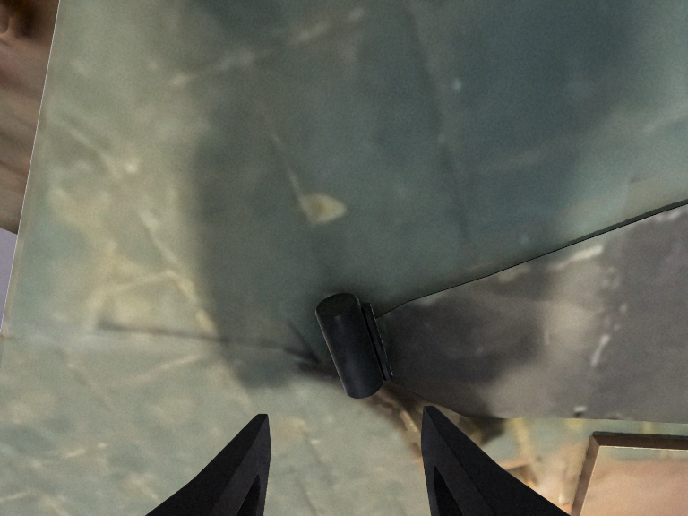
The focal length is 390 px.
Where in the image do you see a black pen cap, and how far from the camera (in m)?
(365, 373), 0.123 m

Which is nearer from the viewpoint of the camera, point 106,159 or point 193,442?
point 106,159

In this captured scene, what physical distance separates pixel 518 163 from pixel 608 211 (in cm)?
3.3

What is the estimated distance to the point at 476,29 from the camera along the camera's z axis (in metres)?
0.10

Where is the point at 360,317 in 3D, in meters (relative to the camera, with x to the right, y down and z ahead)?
(0.005, 0.018, 0.120)

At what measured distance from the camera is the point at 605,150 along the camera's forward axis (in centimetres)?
11.1

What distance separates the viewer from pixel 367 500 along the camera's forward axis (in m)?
0.17

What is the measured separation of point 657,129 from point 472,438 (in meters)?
0.12

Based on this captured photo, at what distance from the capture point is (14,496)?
163 millimetres

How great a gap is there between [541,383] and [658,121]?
0.09 meters

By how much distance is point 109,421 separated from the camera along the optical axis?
148mm

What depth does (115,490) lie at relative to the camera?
0.531 feet

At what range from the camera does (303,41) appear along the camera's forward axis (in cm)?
10.1

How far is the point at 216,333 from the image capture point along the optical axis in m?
0.13

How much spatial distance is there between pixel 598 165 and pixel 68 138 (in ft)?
0.49

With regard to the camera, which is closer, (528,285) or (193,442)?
(528,285)

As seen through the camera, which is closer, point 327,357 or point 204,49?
point 204,49

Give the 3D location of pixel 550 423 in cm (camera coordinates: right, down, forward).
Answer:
(7.8, 6.3, 14.9)
